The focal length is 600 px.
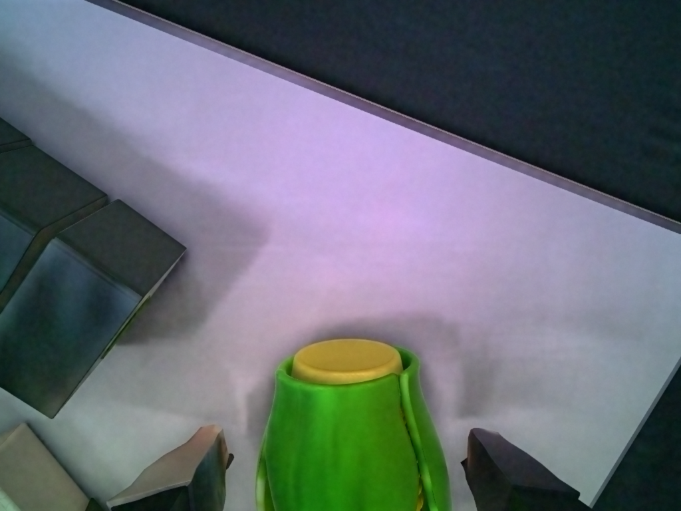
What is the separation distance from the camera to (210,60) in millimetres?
142

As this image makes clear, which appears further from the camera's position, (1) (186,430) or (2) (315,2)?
(1) (186,430)

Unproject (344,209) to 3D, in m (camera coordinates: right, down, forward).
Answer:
(0.001, -0.012, 0.153)

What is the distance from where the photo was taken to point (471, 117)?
0.15 meters

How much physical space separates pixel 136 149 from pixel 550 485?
0.12 metres

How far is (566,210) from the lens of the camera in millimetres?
153

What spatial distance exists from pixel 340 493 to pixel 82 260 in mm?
73

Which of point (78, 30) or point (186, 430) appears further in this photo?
point (186, 430)

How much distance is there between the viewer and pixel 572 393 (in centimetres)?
16.8

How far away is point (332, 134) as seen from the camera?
147 millimetres

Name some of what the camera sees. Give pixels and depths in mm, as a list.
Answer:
- dark segmented block (95, 286): 120 mm

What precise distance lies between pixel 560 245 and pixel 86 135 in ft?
0.40

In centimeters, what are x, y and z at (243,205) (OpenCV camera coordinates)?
(-2.5, -1.3, 15.3)

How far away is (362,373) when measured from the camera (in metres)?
0.13

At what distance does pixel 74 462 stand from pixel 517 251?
14.0 centimetres

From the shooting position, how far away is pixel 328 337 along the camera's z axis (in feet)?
0.54

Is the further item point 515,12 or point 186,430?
point 186,430

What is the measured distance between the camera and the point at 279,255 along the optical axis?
0.514ft
